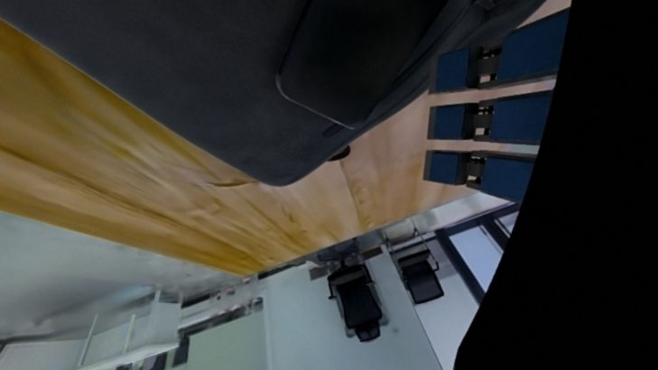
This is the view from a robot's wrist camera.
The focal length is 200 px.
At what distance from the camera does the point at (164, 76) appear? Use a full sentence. In camera coordinates, the point at (164, 76) has a depth of 0.131 meters.
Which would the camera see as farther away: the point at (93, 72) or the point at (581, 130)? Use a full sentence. Ranking the point at (93, 72) and the point at (581, 130) by depth, the farther comes out as the point at (93, 72).
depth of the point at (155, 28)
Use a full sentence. Measured from the camera, the point at (155, 28) is 0.109 meters away.
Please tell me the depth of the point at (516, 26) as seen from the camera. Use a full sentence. Relative to the camera, the point at (516, 26) sits at a depth of 0.206 meters.
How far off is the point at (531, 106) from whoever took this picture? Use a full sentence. The point at (531, 106) has a depth from the camera of 0.107 meters.
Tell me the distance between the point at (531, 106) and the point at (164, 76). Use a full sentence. The 3D distance between the point at (531, 106) and the point at (164, 76) comes to 0.213 meters.
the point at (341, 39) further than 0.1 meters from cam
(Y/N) Y.
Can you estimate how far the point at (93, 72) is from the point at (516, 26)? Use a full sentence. The segment joining the point at (516, 26) and the point at (93, 72) has a length of 0.357 meters.
